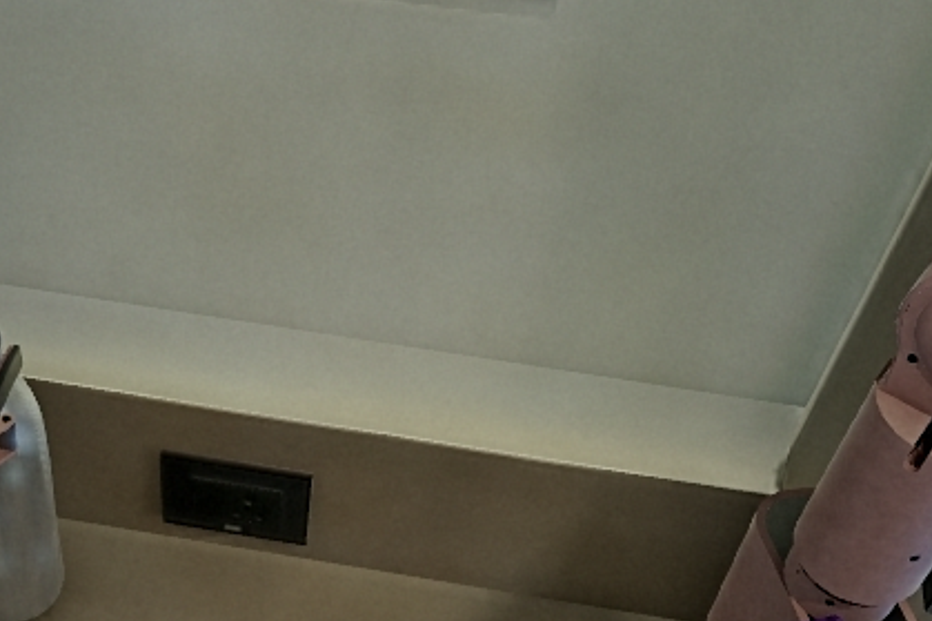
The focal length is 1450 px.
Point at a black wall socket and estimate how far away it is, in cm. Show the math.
Position in the image: (274, 488)
Opposite edges: (160, 484), (308, 509)
Span in the image = √((308 - 160)² + (509 - 484)²) = 150 px
True span ≈ 12.3 cm
Distance = focal length · true span / span in the image = 1450 · 12.3 / 150 = 118.9 cm
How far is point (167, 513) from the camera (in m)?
1.21
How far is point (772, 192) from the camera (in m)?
0.90
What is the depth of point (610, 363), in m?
1.04
